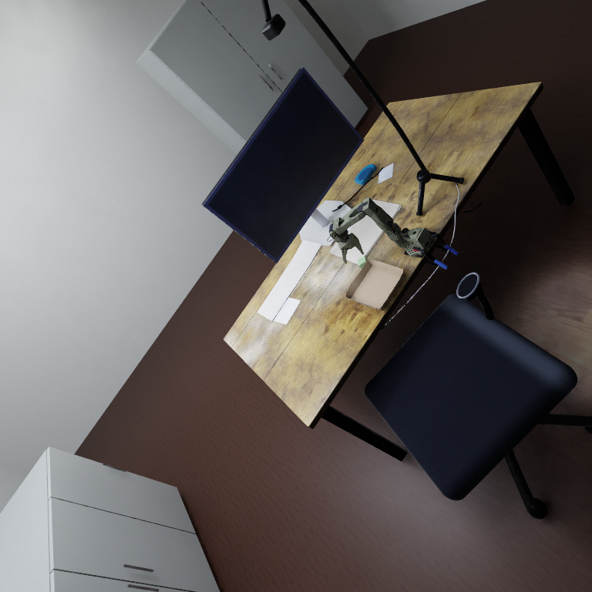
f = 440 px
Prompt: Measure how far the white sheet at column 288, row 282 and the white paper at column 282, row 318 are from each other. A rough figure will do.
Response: Roughly 0.2 m

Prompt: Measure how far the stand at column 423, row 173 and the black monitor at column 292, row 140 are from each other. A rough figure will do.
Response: Roughly 0.5 m

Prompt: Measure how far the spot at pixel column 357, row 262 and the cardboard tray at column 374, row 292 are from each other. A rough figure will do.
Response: Roughly 0.2 m

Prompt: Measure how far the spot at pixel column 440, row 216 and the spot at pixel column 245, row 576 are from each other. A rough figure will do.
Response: Roughly 1.8 m

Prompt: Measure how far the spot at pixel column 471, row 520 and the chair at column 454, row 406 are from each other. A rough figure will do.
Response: Roughly 0.5 m

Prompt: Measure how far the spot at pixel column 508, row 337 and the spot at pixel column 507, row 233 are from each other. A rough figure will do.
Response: Roughly 0.9 m

